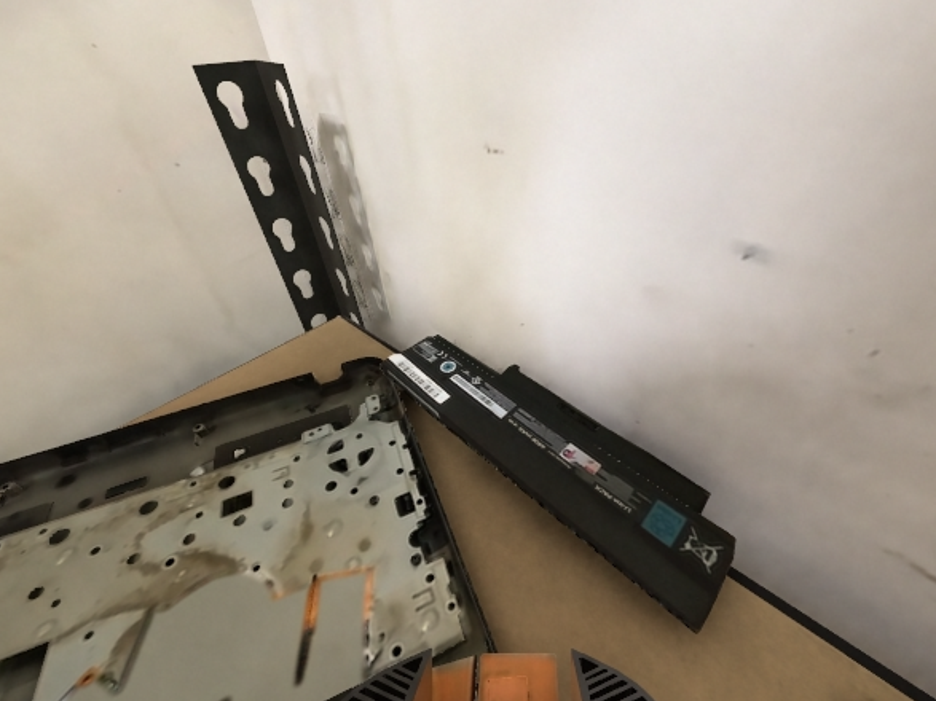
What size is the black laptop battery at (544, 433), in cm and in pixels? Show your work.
True size ≈ 20.5 cm
Edge pixels: (427, 336), (723, 580)
Apparent size = √((723 - 427)² + (580 - 336)²) = 384 px
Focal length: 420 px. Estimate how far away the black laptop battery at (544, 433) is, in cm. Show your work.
Depth = focal length × true size / apparent size = 420 × 20.5 / 384 = 22.4 cm
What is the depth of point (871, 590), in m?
0.173
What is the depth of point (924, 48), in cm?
9.5
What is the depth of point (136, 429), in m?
0.229
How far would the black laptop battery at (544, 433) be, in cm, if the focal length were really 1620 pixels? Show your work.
Depth = focal length × true size / apparent size = 1620 × 20.5 / 384 = 86.5 cm
